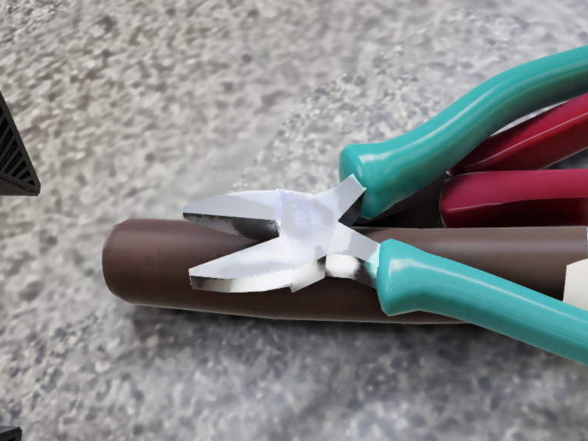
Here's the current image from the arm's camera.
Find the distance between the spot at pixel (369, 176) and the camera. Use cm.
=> 20.2 cm.
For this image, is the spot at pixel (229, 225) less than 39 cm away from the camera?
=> Yes.
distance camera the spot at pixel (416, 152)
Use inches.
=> 8.2 in.
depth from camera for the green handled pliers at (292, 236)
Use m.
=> 0.192 m.
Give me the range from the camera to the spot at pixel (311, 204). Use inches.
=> 7.8 in.
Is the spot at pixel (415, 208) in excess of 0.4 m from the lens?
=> No.
